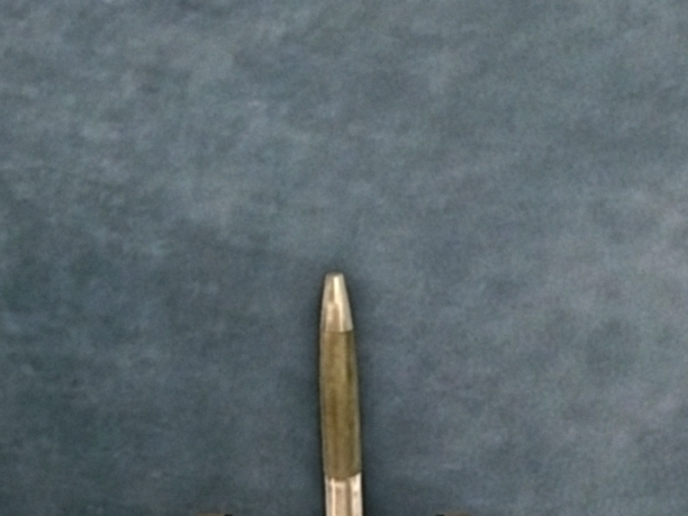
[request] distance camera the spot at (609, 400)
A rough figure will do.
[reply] 0.28 m
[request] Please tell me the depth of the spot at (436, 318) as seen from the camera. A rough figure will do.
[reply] 0.27 m
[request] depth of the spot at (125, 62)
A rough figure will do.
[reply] 0.26 m
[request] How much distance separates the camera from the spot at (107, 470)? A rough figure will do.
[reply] 0.28 m
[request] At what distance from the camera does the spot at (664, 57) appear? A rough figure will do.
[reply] 0.26 m
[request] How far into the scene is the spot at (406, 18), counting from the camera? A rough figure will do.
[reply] 0.26 m
